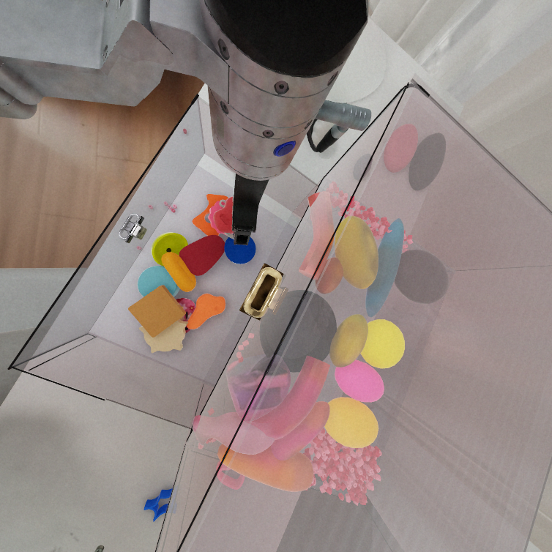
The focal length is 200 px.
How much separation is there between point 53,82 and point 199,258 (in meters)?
0.23

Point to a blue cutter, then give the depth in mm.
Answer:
[166, 493], 307 mm

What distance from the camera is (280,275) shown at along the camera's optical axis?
17.0 centimetres

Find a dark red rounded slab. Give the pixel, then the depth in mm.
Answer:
[195,259], 301 mm

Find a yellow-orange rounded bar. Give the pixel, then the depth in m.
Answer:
(179, 269), 0.284 m

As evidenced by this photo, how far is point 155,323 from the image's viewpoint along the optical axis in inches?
10.92

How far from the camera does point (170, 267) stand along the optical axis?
278 millimetres

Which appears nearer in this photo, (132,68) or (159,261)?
(132,68)

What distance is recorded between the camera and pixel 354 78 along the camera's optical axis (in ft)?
1.31

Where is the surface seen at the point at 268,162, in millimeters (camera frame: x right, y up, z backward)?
(-5, 67, -117)

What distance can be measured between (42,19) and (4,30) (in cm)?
1.4

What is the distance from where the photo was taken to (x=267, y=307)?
16.8cm

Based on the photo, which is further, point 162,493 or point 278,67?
point 162,493

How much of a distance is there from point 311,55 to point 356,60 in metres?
0.52

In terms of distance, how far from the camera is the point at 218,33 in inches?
2.47

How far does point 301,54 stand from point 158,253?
0.945 ft

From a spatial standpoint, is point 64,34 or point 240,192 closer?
point 64,34

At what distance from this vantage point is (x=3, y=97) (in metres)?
0.09

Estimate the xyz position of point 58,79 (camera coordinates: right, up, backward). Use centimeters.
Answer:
(-9.4, 8.5, -8.4)

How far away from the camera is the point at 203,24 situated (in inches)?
2.66
